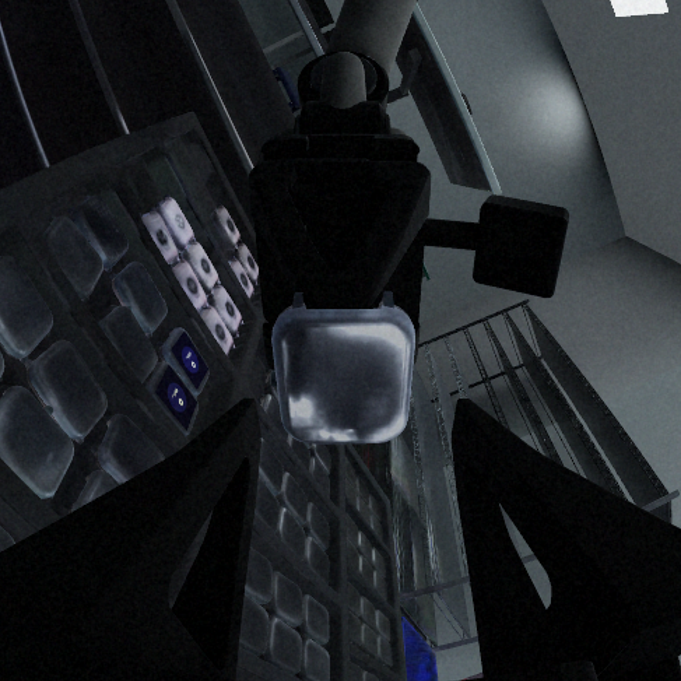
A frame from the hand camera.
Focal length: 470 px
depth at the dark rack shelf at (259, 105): 811 mm
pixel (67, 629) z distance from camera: 37 mm
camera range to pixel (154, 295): 306 mm
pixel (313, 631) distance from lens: 329 mm
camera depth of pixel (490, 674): 78 mm
